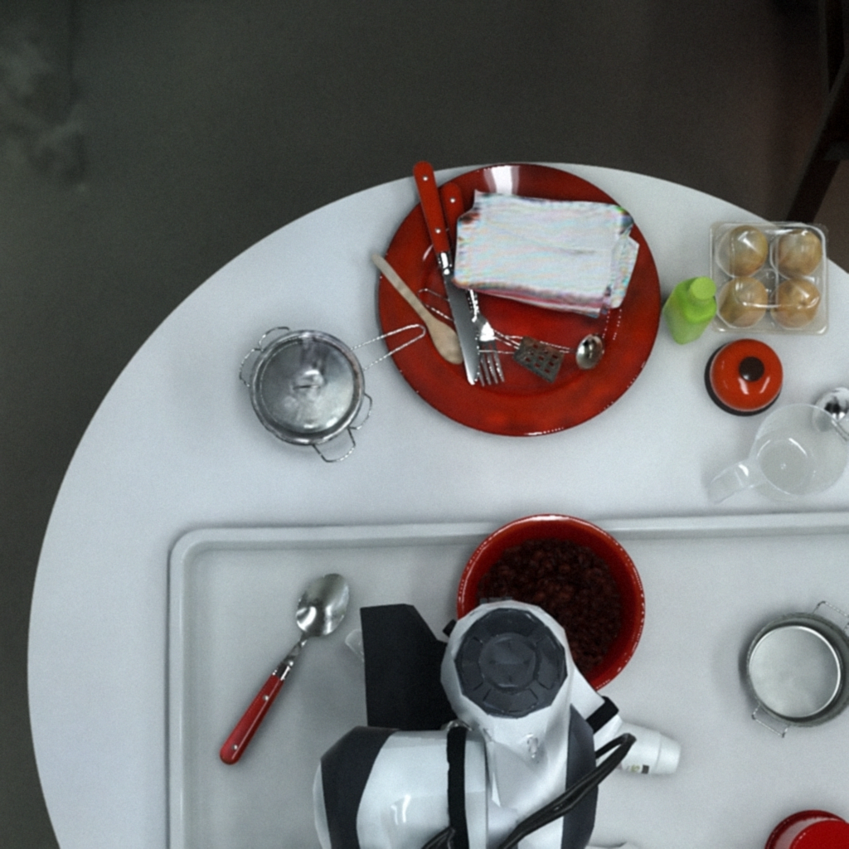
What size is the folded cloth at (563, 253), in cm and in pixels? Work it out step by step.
Actual span ≈ 16.4 cm
Edges: (456, 235), (634, 266)
Apparent span = √((634 − 456)² + (266 − 235)²) = 181 px
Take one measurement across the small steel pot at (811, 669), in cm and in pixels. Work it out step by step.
Actual span ≈ 9.9 cm
Edges: (796, 612), (796, 727)
Apparent span = 727 − 612 = 115 px
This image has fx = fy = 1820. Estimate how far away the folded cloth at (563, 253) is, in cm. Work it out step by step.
Depth = focal length × actual span ÷ apparent span = 1820 × 16.4 ÷ 181 = 164.9 cm
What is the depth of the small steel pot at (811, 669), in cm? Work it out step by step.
Depth = focal length × actual span ÷ apparent span = 1820 × 9.9 ÷ 115 = 156.7 cm
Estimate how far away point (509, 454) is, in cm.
165.8
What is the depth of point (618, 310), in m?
1.672
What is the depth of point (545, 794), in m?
1.148
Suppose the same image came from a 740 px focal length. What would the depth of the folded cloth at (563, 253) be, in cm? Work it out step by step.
Depth = focal length × actual span ÷ apparent span = 740 × 16.4 ÷ 181 = 67.0 cm
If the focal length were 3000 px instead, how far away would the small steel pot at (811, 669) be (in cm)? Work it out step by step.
Depth = focal length × actual span ÷ apparent span = 3000 × 9.9 ÷ 115 = 258.3 cm
